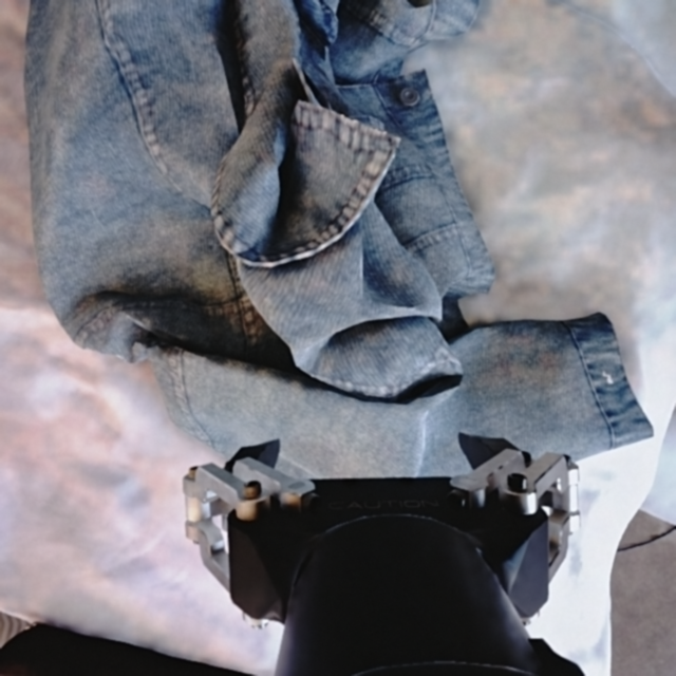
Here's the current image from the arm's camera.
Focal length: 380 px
Could you tell me how far apart the spot at (596, 575) and the spot at (340, 385) really are? Tell me briefly. Around 355 mm, point to point.
What distance is the spot at (596, 575) from the camera at? Tell me briefly. Looks like 372 mm.
Let me know the depth of the spot at (480, 148). Tell me briefly. 356 mm or so.
What's the 3D distance the spot at (489, 578) to the spot at (58, 201)? Tell me briefly. Approximately 345 mm.
If I drew a straight line from the spot at (32, 267) to the spot at (611, 78), how long would it be? Tell me briefly. Estimated: 529 mm.
